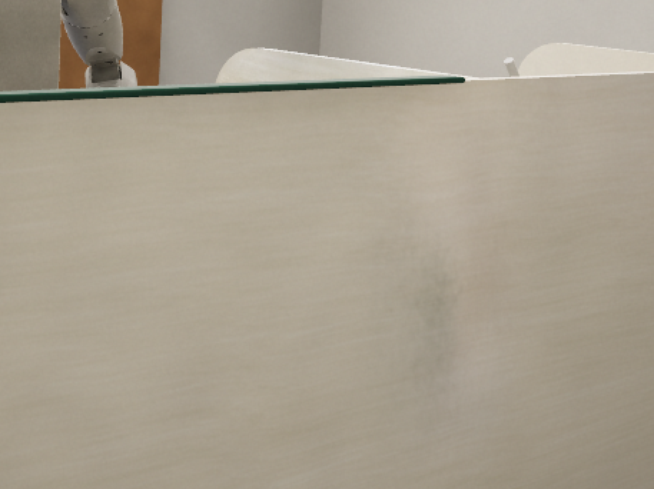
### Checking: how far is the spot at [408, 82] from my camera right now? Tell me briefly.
Estimated at 7.6 feet.

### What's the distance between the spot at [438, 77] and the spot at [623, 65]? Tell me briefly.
Estimated: 3.5 feet.

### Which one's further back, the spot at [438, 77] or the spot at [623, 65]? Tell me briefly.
The spot at [623, 65], it's more distant.

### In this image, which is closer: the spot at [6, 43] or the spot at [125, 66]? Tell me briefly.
The spot at [6, 43] is nearer.

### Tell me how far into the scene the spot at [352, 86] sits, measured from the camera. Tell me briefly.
The depth is 7.3 feet.

